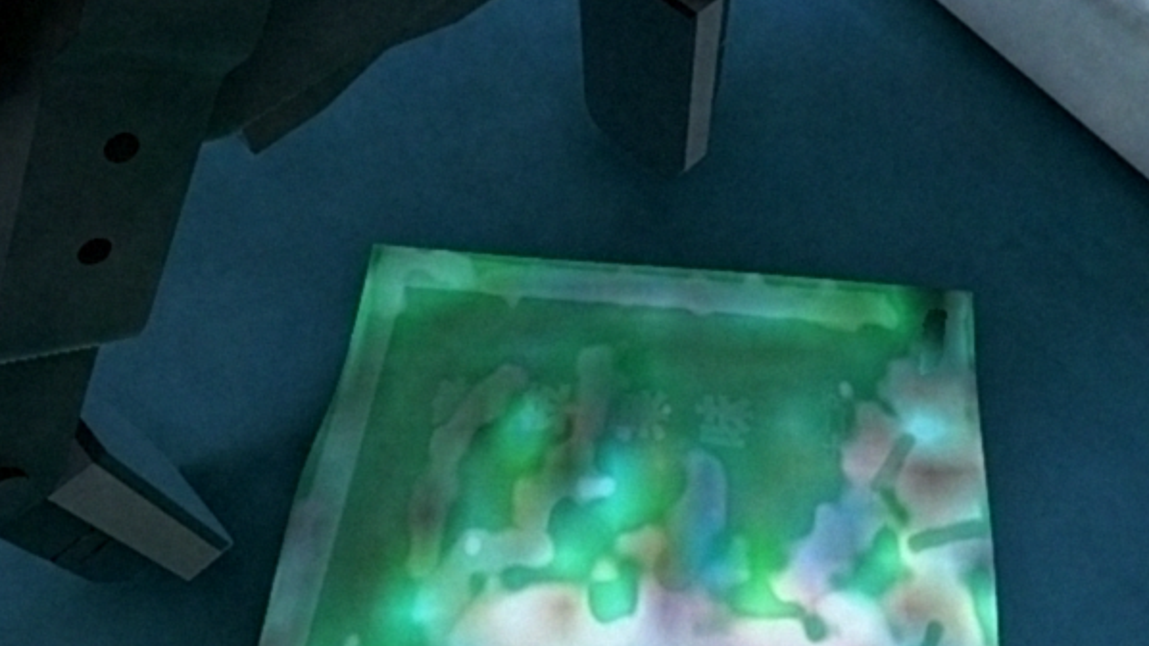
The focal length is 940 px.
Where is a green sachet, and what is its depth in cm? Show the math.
Location: (681, 473)
Edge pixels: (278, 559), (997, 617)
Span in pixels = √((997 - 278)² + (617 - 559)²) = 721 px
Actual span ≈ 9.8 cm
Depth = focal length · actual span / span in pixels = 940 · 9.8 / 721 = 12.8 cm
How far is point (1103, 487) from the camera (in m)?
0.14
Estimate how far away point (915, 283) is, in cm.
15.6
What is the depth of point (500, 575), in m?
0.12
